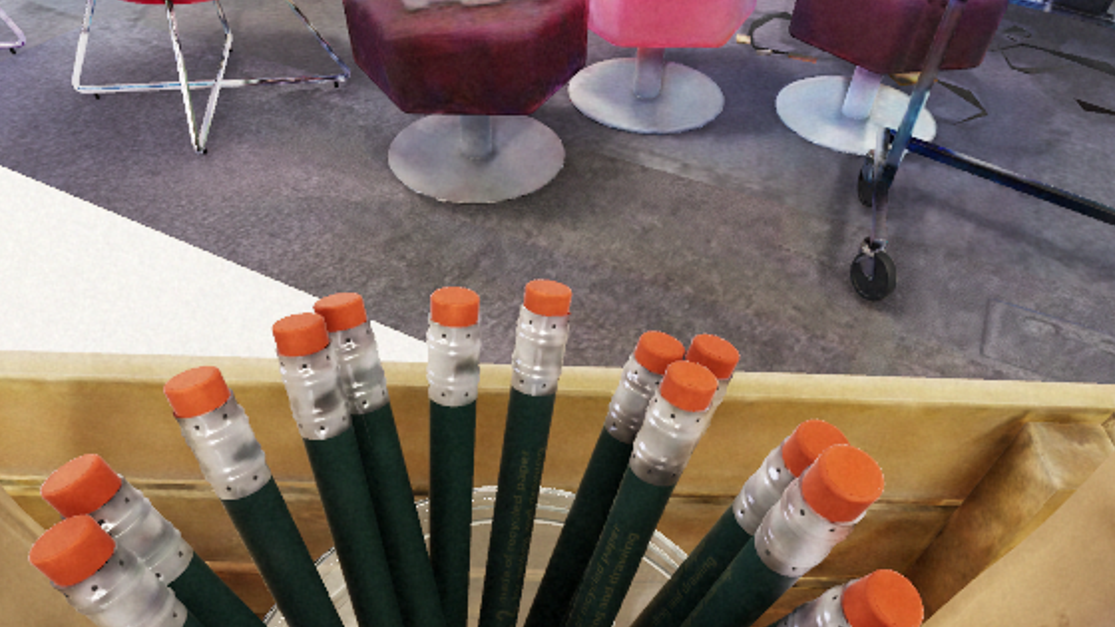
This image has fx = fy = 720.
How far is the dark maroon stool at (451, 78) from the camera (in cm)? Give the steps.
Physical size ≈ 43.4 cm
Opposite edges: (370, 78), (570, 78)
Size in pixels = 570 - 370 = 200 px
Depth = focal length × physical size / size in pixels = 720 × 43.4 / 200 = 156.2 cm
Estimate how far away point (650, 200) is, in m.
1.75
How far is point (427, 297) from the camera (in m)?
1.50
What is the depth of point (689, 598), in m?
0.11
